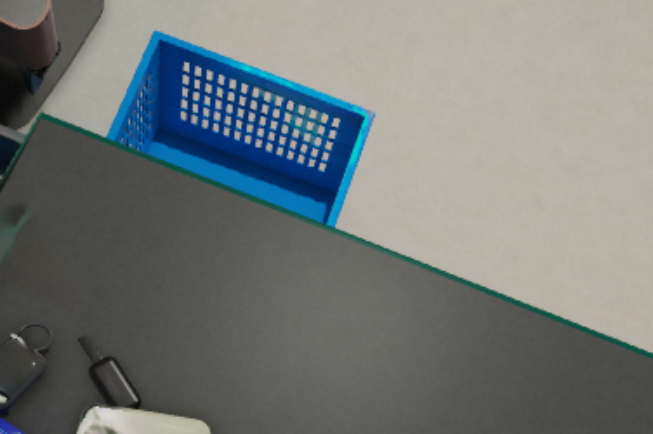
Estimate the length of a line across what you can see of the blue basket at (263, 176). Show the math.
Actual span ≈ 34.1 cm
Edges: (131, 81), (354, 169)
Span in pixels = √((354 − 131)² + (169 − 81)²) = 240 px
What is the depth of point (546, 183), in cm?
206.2
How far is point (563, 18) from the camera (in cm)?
217.6
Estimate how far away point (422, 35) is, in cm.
211.1
